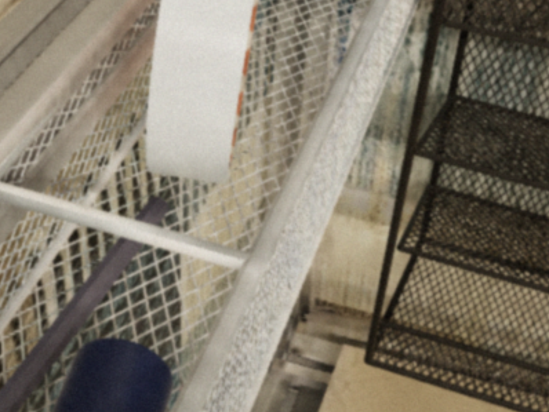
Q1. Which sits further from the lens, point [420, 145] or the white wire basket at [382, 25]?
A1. Point [420, 145] is further.

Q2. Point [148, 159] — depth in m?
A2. The camera is 0.284 metres from point [148, 159].

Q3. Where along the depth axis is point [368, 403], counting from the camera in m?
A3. Roughly 0.680 metres from the viewpoint.

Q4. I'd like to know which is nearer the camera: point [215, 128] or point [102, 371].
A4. That would be point [102, 371].

